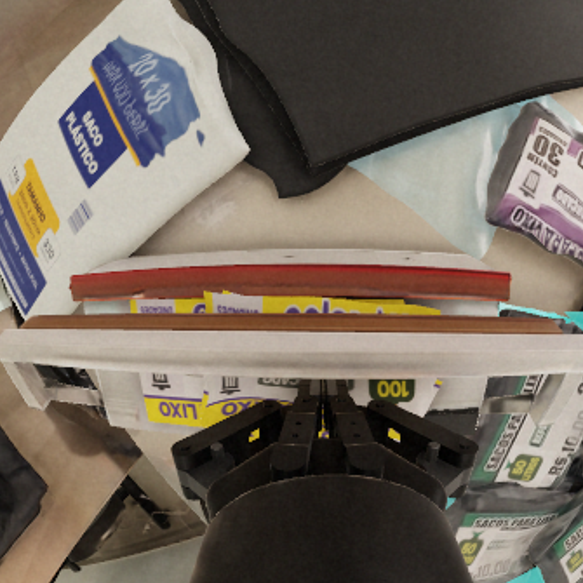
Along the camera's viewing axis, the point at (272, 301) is 19.8 centimetres out.
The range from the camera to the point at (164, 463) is 30.9 centimetres.
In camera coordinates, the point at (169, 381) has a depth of 21.6 centimetres.
